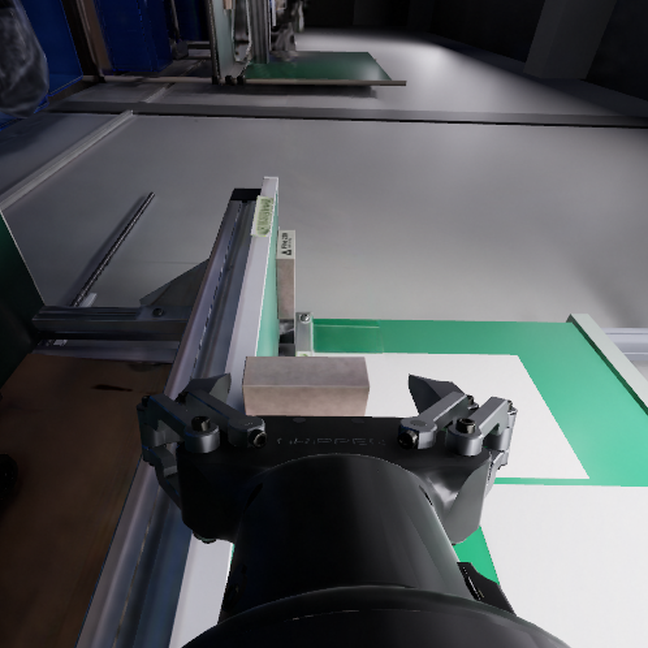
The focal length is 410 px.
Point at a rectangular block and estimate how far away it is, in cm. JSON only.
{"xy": [286, 306], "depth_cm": 56.4}
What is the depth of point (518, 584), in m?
0.368
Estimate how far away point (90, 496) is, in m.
0.467
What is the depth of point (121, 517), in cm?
20.1
